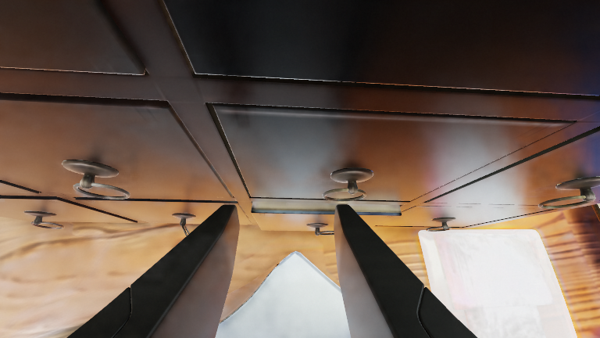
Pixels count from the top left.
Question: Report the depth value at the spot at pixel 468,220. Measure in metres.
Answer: Around 0.204 m.

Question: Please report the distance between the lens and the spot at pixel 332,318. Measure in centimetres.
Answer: Around 21.6 cm.

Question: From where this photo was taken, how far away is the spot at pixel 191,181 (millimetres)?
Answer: Around 111 mm.

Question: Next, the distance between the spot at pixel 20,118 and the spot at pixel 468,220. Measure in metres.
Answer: Around 0.251 m.

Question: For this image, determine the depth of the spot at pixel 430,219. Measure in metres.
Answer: Around 0.202 m.

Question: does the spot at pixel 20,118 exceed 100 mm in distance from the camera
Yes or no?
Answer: No.

